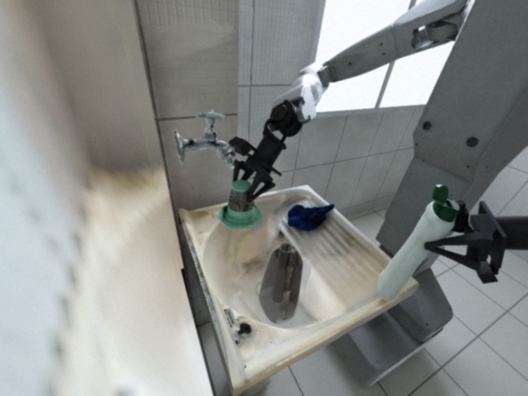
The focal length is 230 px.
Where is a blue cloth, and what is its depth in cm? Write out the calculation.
Location: (312, 218)
Endpoints: (288, 218), (326, 217)
Apparent size = √((326 − 288)² + (218 − 217)²) = 38 px
Physical size ≈ 13.3 cm
Distance from the camera = focal length × physical size ÷ apparent size = 230 × 13.3 ÷ 38 = 80.5 cm
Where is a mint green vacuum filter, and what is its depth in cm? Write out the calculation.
Location: (243, 217)
Endpoints: (231, 190), (244, 228)
Apparent size = √((244 − 231)² + (228 − 190)²) = 40 px
Physical size ≈ 9.9 cm
Distance from the camera = focal length × physical size ÷ apparent size = 230 × 9.9 ÷ 40 = 56.9 cm
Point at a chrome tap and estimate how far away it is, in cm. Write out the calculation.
Location: (205, 139)
Endpoints: (174, 138), (227, 144)
Apparent size = √((227 − 174)² + (144 − 138)²) = 53 px
Physical size ≈ 9.0 cm
Distance from the camera = focal length × physical size ÷ apparent size = 230 × 9.0 ÷ 53 = 39.1 cm
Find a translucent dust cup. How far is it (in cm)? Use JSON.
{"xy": [283, 280], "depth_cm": 58.8}
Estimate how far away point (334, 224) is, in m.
0.82
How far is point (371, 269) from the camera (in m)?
0.67
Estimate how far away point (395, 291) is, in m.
0.50
